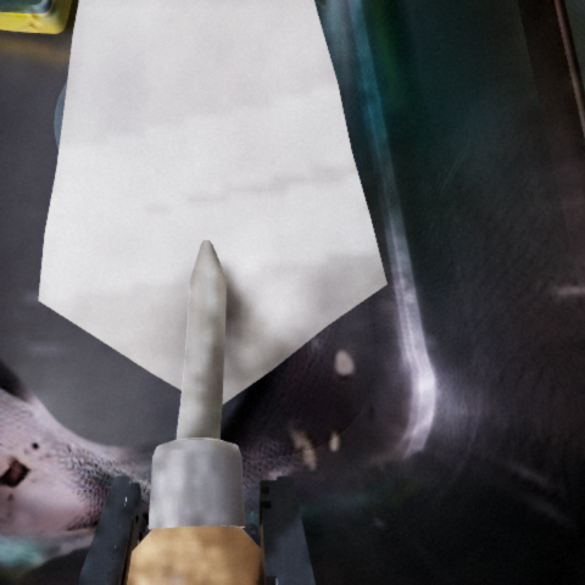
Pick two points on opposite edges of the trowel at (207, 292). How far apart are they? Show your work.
Actual size ≈ 9.9 cm
Opposite edges: (39, 292), (374, 292)
Apparent size = 374 - 39 = 335 px
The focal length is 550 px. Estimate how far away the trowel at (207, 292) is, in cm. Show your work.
Depth = focal length × actual size / apparent size = 550 × 9.9 / 335 = 16.3 cm
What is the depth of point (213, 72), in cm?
16.1
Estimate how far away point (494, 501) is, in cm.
21.0
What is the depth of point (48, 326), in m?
0.279
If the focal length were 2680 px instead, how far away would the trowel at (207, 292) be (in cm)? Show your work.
Depth = focal length × actual size / apparent size = 2680 × 9.9 / 335 = 79.2 cm
